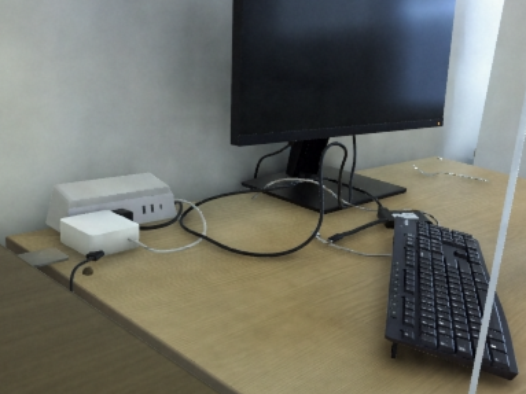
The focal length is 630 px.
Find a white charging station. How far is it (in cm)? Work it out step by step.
Position in the image: (144, 205)
Opposite edges: (48, 210), (172, 194)
Apparent span = √((172 - 48)² + (210 - 194)²) = 125 px
Actual span ≈ 19.1 cm
Depth = focal length × actual span / apparent span = 630 × 19.1 / 125 = 96.3 cm
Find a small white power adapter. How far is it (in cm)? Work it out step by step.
Position in the image: (96, 236)
Opposite edges: (60, 232), (138, 232)
Apparent span = 138 - 60 = 78 px
Actual span ≈ 10.6 cm
Depth = focal length × actual span / apparent span = 630 × 10.6 / 78 = 85.6 cm
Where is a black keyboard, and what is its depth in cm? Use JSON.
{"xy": [418, 306], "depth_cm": 74.5}
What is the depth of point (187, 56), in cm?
108.4
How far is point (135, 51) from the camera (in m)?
1.006
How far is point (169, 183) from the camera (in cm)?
113.3
